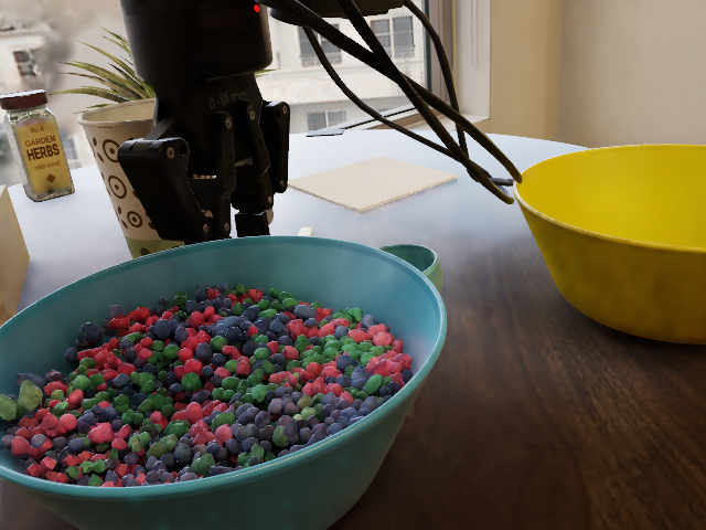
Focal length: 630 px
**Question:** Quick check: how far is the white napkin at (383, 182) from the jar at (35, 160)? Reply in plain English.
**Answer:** They're about 350 millimetres apart.

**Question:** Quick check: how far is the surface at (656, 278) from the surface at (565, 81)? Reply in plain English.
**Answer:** They're about 1778 millimetres apart.

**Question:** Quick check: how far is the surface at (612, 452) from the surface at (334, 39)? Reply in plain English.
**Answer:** They're about 189 millimetres apart.

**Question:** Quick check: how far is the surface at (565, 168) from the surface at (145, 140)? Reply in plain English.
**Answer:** They're about 255 millimetres apart.

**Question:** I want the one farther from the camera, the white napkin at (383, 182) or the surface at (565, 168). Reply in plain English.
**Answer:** The more distant is the white napkin at (383, 182).

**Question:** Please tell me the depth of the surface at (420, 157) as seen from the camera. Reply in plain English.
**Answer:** I'd say 684 millimetres.

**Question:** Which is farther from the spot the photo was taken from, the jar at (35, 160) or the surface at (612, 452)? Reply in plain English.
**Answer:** That's the jar at (35, 160).

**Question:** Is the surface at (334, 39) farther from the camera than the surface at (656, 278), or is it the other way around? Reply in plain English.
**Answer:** The surface at (656, 278) is deeper.

